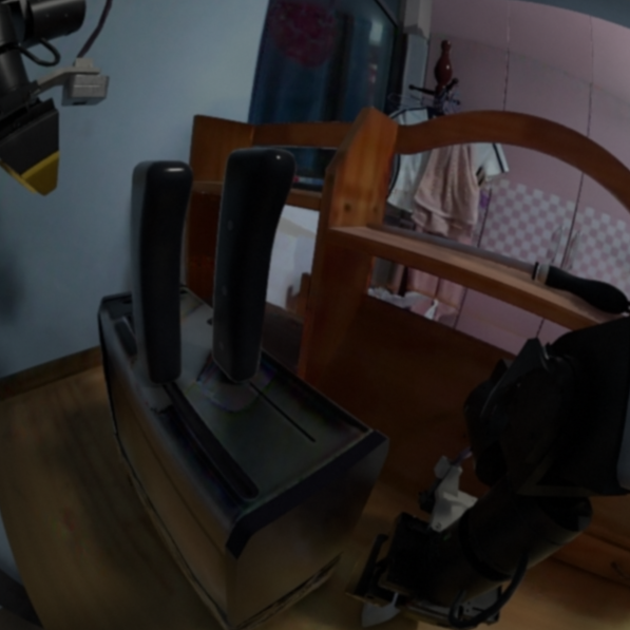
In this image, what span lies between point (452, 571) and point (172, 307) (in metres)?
0.202

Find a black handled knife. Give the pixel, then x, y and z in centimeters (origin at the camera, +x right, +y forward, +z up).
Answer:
(161, 336), at (-6.2, 11.9, -0.8)

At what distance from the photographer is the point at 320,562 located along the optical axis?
160 millimetres

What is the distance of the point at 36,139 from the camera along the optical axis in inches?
5.68

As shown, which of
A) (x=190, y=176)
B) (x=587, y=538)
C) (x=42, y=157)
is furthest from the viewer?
(x=587, y=538)

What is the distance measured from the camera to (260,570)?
9.6cm

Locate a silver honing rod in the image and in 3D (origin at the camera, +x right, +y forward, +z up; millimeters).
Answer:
(612, 304), at (277, 205, 12)

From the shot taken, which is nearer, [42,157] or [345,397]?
[42,157]

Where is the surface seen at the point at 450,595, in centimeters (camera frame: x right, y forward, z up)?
(8.3, 12.7, -16.9)

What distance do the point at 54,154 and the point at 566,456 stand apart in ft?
1.133

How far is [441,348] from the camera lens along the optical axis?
1.230 ft

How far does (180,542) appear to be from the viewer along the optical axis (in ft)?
0.503

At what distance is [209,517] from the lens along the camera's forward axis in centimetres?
9.3

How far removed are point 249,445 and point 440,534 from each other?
0.144m

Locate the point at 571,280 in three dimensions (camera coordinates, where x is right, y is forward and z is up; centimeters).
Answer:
(24.3, 23.3, 3.5)

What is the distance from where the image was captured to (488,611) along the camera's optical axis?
81 millimetres

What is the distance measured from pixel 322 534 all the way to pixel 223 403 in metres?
0.079

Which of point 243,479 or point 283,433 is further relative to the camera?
point 283,433

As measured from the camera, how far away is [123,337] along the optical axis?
0.164 metres
